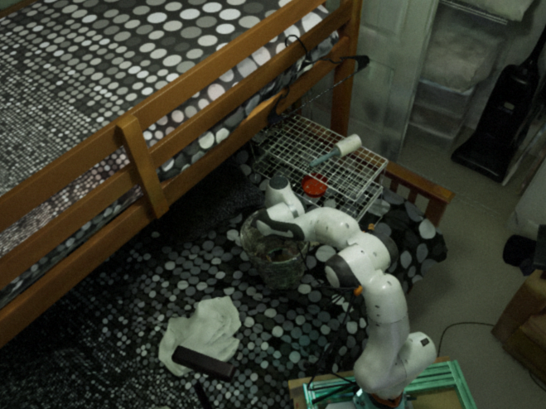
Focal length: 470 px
Of point column 41, row 347 and the vacuum cleaner near column 455, row 159, the camera is farther from the vacuum cleaner near column 455, row 159.
The distance from the camera to point column 359, row 14 exceeds that to point column 32, row 198 by 2.4 feet.
The scene depth at the lint roller near column 340, row 146 is 6.2 feet.
Measured from the camera, the black clothes hanger near column 361, row 64 is 5.3 feet away.
Point column 169, row 185 is at a depth of 4.6 feet.
Point column 186, row 389 and the black clothes hanger near column 361, row 64 are 4.3 feet apart.
Between point column 402, row 214 and point column 466, row 271, the more distant from the lens is point column 466, row 271.
From the viewpoint of this photo, point column 186, row 389 is 5.6 feet away.
